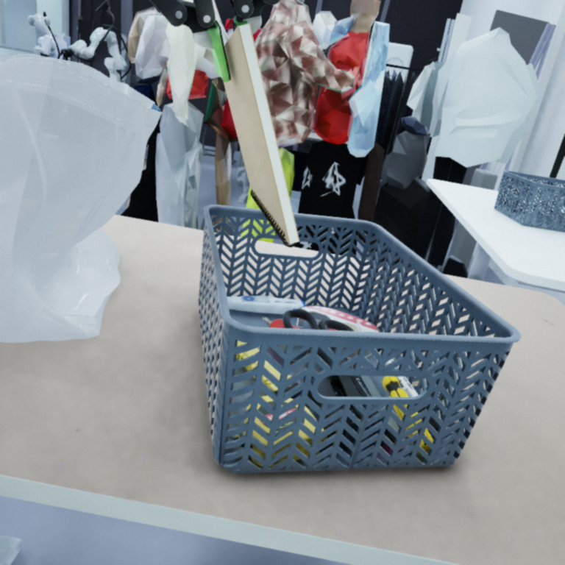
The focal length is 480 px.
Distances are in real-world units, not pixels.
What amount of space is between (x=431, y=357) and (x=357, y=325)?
0.687ft

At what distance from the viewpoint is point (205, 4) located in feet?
1.083

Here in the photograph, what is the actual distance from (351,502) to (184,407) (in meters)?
0.157

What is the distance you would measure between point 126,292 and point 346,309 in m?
0.283

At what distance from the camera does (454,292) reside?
0.427 metres

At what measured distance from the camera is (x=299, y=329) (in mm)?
301

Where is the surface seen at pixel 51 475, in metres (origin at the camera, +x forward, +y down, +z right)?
(0.324, 0.130, -0.156)

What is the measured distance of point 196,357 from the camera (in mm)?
484

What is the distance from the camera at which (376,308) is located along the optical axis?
1.876 feet

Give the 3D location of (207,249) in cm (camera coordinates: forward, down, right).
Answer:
(49.4, -3.4, -7.8)

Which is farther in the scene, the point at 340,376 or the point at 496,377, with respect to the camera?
the point at 340,376

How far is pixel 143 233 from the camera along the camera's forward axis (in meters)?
0.806

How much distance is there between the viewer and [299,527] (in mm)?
318

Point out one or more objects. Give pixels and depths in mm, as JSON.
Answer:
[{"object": "brown spiral notebook", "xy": [250, 115], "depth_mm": 337}, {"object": "blue-grey basket", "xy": [225, 402], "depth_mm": 326}, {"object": "black scissors", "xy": [301, 312], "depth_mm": 521}]

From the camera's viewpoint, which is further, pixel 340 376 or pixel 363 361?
pixel 340 376

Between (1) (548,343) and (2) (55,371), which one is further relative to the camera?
(1) (548,343)

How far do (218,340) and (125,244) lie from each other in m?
0.454

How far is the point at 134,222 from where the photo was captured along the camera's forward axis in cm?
85.3
